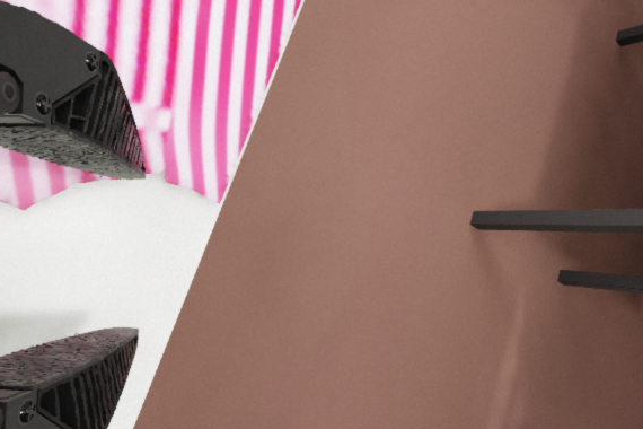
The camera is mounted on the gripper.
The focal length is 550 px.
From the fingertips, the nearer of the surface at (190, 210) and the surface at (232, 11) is the surface at (190, 210).
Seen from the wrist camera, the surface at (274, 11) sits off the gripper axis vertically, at 0.116 meters up.
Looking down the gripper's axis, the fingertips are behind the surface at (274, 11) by 0.068 meters.
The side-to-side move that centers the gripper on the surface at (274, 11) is 0.036 meters to the right.
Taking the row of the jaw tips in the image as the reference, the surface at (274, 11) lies above it.
